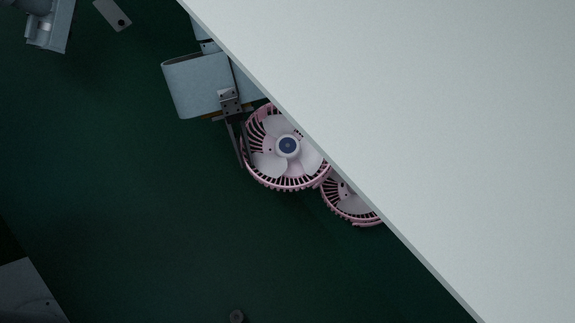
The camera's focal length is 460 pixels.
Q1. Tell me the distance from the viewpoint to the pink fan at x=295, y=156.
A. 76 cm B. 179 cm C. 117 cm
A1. A

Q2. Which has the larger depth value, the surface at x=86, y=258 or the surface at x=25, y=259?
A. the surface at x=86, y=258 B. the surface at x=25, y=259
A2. B

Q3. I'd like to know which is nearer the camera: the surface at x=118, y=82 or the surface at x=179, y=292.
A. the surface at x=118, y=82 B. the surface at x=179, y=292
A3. B

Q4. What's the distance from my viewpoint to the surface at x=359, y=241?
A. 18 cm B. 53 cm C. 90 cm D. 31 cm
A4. C

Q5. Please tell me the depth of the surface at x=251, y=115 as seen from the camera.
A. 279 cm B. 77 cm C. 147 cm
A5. B

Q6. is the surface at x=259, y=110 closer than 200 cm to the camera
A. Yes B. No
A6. A

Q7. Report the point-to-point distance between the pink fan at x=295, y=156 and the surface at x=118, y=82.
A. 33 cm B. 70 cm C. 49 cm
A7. C

